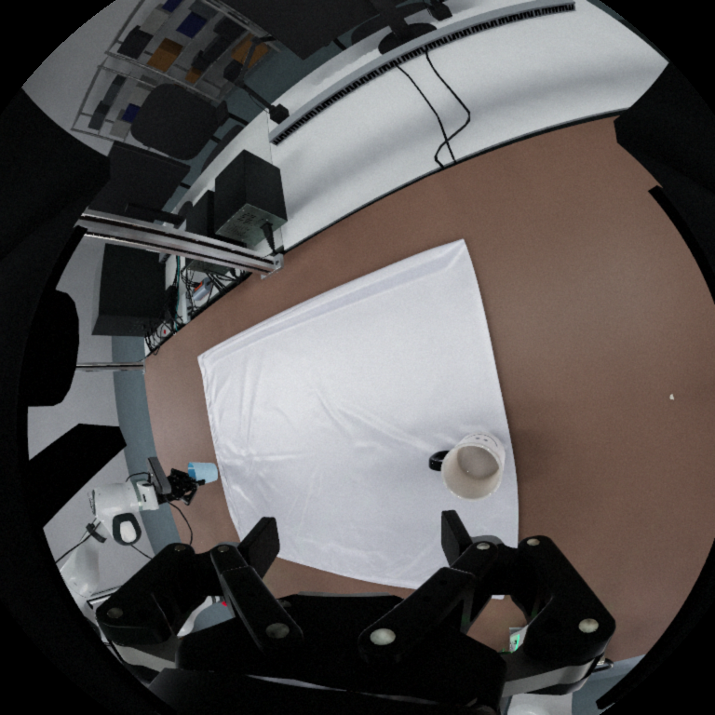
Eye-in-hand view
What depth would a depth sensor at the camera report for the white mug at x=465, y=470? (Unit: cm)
47.4cm

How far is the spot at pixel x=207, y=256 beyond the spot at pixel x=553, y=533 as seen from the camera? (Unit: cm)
18.7cm

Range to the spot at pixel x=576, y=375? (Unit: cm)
38.6cm

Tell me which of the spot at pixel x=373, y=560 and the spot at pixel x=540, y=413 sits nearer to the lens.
the spot at pixel x=540, y=413

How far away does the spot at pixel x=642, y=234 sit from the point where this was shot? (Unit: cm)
30.4cm

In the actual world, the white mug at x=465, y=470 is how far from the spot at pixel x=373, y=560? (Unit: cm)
33.2cm

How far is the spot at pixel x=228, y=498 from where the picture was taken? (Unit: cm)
88.9cm

